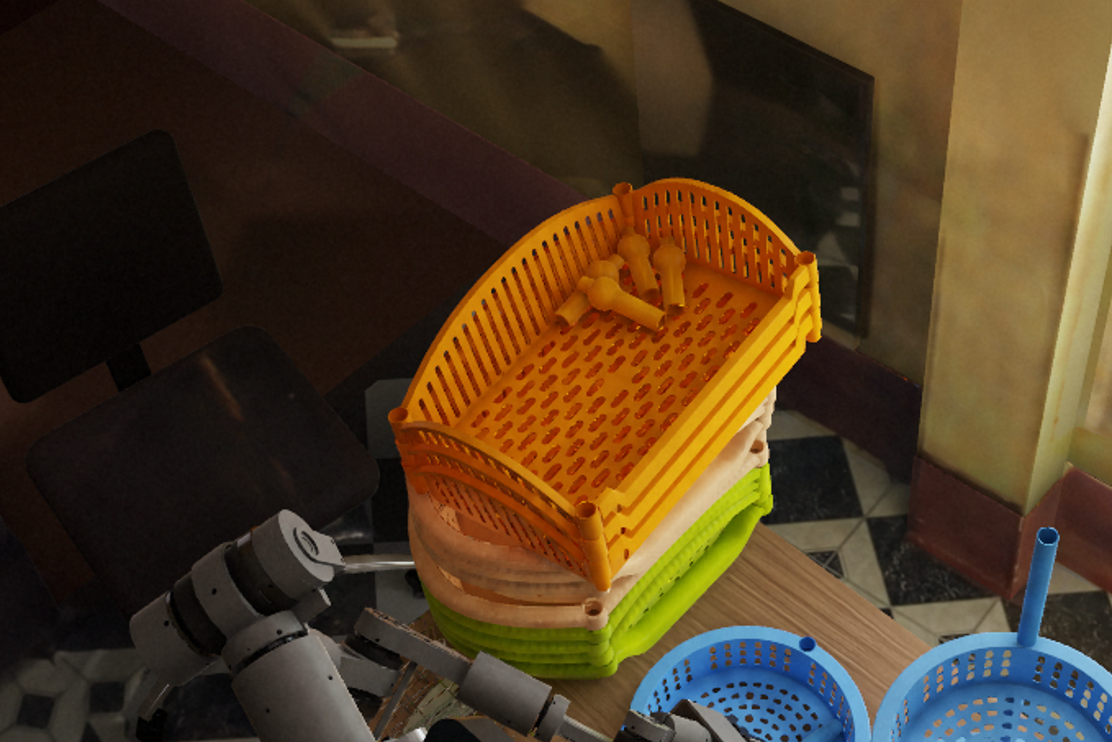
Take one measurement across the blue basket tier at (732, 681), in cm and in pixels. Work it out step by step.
Actual span ≈ 26.4 cm
Opposite edges: (656, 662), (867, 715)
Apparent span = √((867 − 656)² + (715 − 662)²) = 218 px
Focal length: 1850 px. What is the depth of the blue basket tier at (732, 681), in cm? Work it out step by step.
Depth = focal length × actual span ÷ apparent span = 1850 × 26.4 ÷ 218 = 224.0 cm
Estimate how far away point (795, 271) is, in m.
2.133
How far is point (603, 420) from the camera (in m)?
2.168
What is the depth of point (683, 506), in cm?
222.4
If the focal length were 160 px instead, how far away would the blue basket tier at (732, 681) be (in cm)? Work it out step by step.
Depth = focal length × actual span ÷ apparent span = 160 × 26.4 ÷ 218 = 19.4 cm
